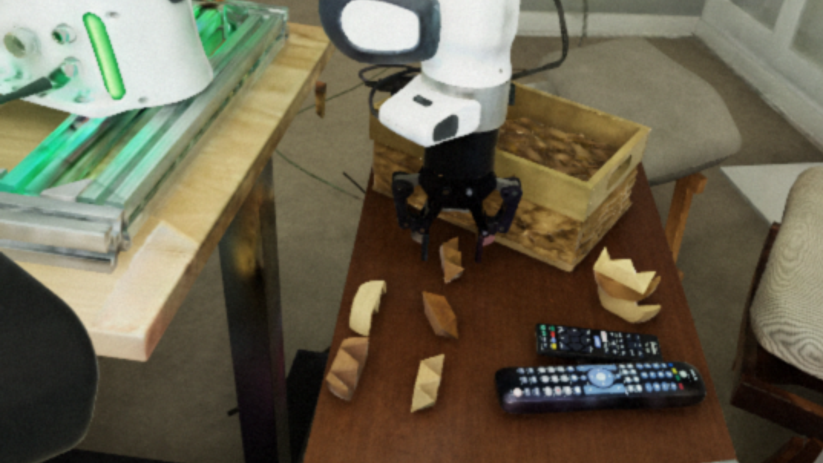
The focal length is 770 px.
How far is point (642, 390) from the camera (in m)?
0.733
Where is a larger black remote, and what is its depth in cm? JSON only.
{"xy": [511, 397], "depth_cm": 70.9}
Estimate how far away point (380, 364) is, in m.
0.760
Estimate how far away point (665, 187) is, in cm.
227.2
